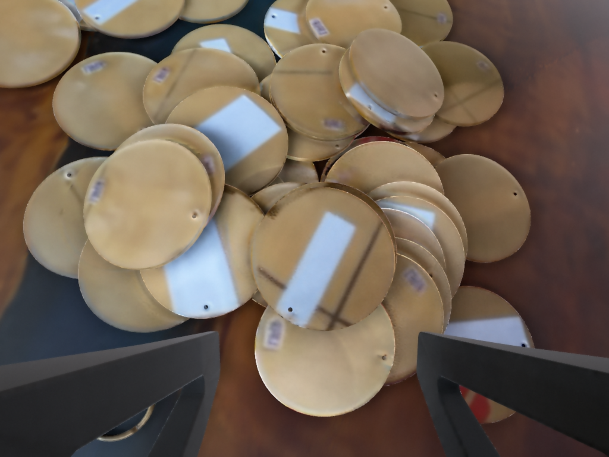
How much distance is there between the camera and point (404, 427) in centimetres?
11.8

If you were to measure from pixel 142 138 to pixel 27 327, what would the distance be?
3.19 inches

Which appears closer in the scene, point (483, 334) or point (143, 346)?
point (143, 346)

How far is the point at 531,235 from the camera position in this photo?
14.6 cm

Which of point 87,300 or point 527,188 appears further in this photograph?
point 527,188

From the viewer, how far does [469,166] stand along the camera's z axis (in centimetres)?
14.6

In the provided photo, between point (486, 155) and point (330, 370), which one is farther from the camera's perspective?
point (486, 155)

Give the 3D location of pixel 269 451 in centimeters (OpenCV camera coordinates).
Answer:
(-1.2, 7.9, 11.1)

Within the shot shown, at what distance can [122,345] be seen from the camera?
11.6 centimetres

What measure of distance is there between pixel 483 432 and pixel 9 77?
213 mm

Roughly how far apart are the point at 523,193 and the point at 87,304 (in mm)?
188

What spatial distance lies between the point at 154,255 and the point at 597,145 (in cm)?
22.0

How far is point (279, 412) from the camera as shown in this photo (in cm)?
11.5

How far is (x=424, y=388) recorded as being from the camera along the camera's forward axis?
0.090 meters

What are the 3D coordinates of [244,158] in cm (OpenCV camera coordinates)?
(-2.4, -2.8, 12.7)

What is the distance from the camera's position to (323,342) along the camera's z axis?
0.113 meters

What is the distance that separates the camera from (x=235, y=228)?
11.6 centimetres
